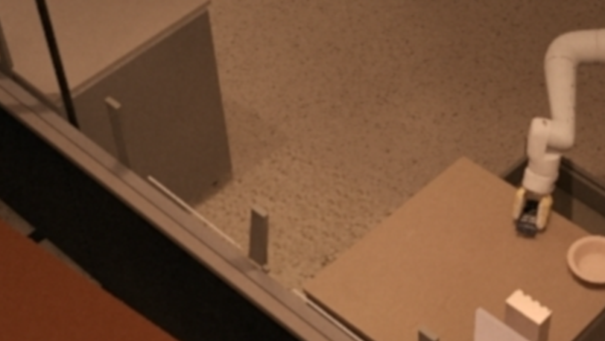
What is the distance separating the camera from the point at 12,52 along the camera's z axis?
4207mm

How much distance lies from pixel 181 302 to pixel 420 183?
120.6 centimetres

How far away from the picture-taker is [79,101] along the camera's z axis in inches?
161.68

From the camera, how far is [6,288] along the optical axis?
138.98 inches

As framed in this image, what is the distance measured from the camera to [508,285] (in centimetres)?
342.5

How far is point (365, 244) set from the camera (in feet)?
11.66

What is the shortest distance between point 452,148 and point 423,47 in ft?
1.98

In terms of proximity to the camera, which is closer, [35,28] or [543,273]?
[543,273]

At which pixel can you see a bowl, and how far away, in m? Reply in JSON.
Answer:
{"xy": [598, 261], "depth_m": 3.457}

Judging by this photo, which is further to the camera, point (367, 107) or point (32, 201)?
point (367, 107)

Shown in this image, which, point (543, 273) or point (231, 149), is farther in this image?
point (231, 149)

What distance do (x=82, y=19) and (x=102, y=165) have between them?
0.64m

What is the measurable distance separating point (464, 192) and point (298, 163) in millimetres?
1429

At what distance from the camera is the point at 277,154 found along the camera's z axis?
5047mm

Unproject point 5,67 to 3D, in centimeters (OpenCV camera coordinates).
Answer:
(-96.7, -33.4, 417.3)

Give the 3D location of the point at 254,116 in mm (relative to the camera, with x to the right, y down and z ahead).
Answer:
(-195, -220, 5201)

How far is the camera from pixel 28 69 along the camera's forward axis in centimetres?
414.5

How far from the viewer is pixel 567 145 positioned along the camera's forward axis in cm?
338.3
